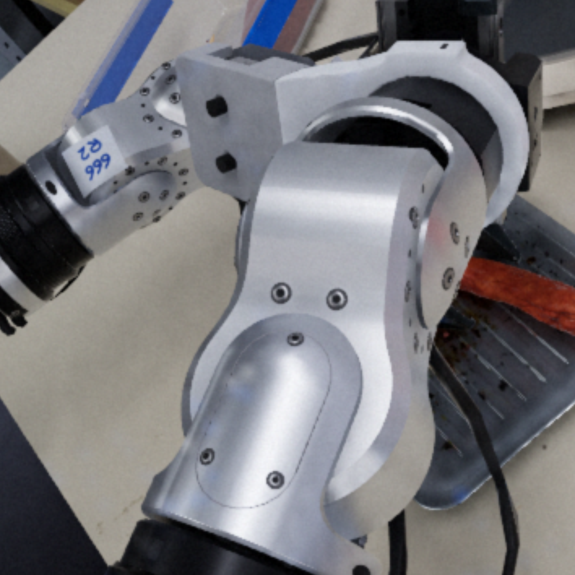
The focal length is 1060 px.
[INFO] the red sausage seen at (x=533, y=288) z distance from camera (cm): 47.2
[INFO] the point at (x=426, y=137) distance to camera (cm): 29.4
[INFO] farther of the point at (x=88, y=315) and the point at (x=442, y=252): point at (x=88, y=315)
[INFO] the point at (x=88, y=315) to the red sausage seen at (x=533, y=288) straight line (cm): 32.0
